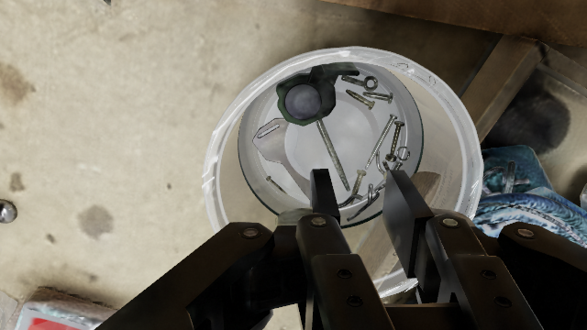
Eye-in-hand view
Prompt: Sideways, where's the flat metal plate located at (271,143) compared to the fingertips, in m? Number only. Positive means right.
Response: -0.033

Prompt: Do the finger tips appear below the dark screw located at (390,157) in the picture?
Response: yes

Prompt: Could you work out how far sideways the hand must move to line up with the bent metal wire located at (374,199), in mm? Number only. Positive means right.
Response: +25

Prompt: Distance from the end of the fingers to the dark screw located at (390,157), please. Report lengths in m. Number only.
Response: 0.085

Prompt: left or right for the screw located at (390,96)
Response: right

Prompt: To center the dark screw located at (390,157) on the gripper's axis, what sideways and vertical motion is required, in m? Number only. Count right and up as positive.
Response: +0.032, -0.016

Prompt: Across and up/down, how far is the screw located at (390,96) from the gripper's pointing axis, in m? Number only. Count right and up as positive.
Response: +0.029, +0.017

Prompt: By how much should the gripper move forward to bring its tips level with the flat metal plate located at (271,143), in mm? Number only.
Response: 82

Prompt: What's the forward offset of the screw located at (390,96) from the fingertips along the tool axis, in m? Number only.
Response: 0.078

